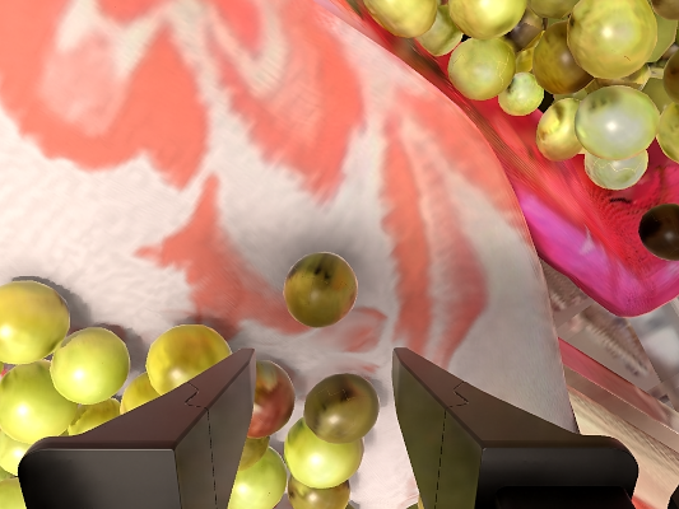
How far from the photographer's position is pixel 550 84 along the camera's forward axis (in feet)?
0.96

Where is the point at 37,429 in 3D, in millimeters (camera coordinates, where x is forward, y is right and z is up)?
(257, -121, -70)

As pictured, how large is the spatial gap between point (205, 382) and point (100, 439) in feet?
0.12

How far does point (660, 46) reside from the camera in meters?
0.29

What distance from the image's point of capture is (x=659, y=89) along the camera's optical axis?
1.000 ft

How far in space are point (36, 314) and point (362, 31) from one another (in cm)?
16.0

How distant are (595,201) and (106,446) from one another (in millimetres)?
292

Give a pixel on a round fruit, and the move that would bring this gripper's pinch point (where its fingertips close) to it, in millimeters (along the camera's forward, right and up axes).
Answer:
(328, 295), offset (31, 1, 16)

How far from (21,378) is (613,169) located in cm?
28.0

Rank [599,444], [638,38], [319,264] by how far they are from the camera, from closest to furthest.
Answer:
[599,444] → [319,264] → [638,38]

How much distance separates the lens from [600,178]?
32.4cm

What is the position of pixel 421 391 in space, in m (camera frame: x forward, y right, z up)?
(0.155, 0.019, -0.032)

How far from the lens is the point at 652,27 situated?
0.25 metres

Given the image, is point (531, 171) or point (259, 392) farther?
point (531, 171)

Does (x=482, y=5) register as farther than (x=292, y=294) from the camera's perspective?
Yes

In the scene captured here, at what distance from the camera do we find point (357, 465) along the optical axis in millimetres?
286

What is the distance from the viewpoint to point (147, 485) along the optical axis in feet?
0.39

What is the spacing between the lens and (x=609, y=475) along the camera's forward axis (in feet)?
0.39
